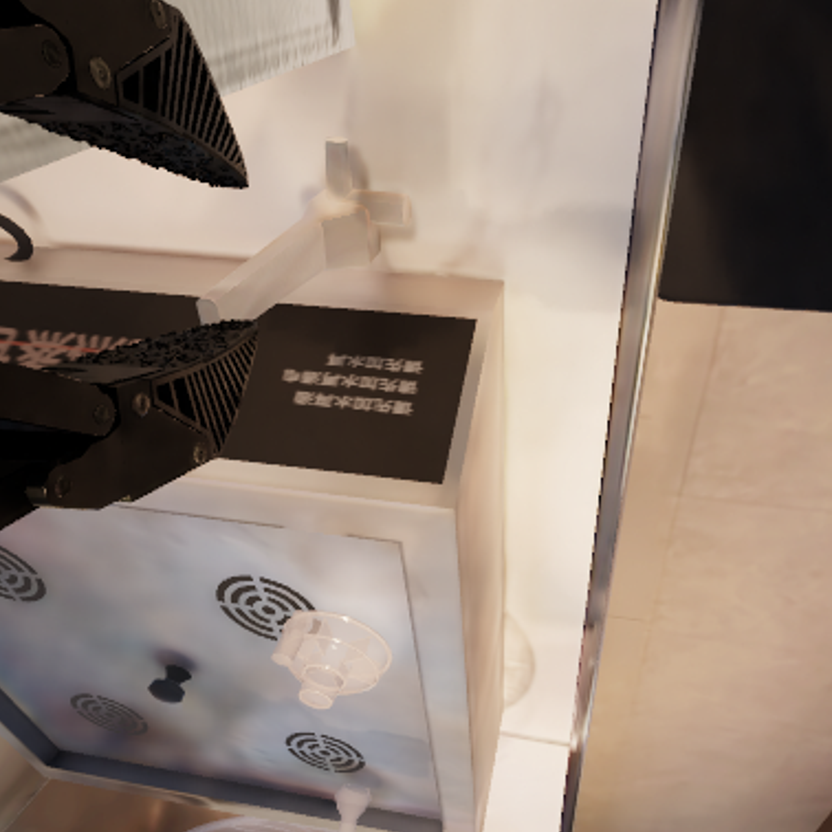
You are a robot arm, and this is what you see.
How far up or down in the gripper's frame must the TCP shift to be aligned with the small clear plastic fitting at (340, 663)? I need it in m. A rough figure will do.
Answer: down by 0.25
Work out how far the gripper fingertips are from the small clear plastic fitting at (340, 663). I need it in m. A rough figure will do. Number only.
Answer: 0.29
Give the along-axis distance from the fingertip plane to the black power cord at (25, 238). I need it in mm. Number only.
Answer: 202
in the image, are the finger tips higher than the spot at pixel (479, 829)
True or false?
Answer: True
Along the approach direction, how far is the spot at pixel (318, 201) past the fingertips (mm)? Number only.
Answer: 177
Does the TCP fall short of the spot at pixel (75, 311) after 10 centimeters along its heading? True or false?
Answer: True
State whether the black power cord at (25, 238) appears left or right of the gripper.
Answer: left
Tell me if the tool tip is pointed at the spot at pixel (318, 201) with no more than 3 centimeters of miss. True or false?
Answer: False
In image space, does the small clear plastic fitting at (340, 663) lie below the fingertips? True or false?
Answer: True
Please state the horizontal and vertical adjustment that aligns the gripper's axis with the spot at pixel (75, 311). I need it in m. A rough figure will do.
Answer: left by 0.19, down by 0.03
